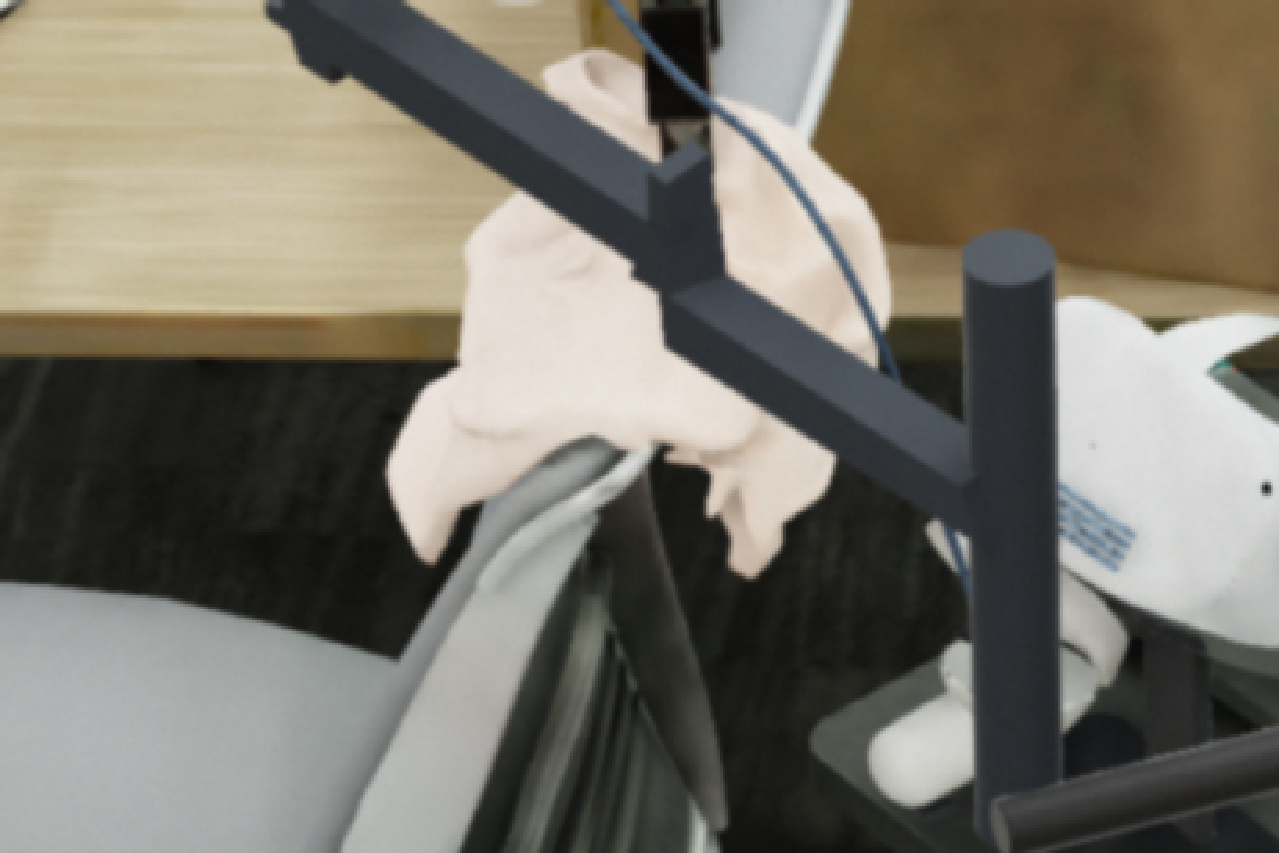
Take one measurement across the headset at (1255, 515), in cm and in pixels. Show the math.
Physical size ≈ 15.0 cm
Edges: (1240, 669), (1275, 318)
Apparent size = sqrt((1275 - 1240)^2 + (669 - 318)^2) = 353 px
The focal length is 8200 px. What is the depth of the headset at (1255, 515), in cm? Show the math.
Distance from the camera = focal length * physical size / apparent size = 8200 * 15.0 / 353 = 348.4 cm
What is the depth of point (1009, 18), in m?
3.928
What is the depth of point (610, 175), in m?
3.119
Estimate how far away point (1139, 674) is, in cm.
365.3
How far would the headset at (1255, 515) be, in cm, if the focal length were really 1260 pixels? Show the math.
Distance from the camera = focal length * physical size / apparent size = 1260 * 15.0 / 353 = 53.5 cm
